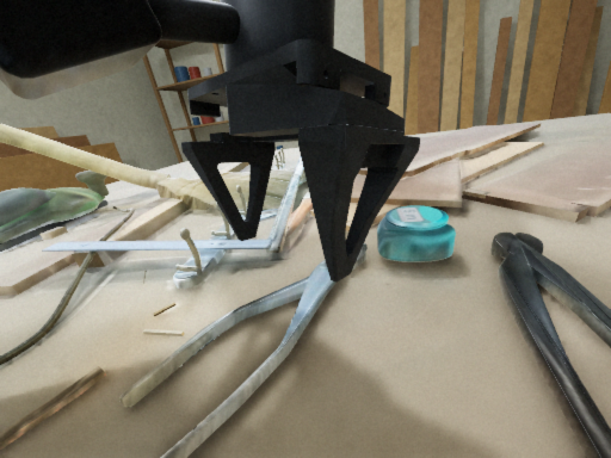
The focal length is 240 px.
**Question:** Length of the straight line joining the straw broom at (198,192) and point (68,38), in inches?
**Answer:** Looks like 17 inches.

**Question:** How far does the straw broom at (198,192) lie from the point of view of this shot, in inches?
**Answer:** The straw broom at (198,192) sits about 18 inches away.

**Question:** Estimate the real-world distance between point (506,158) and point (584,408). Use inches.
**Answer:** Approximately 20 inches.

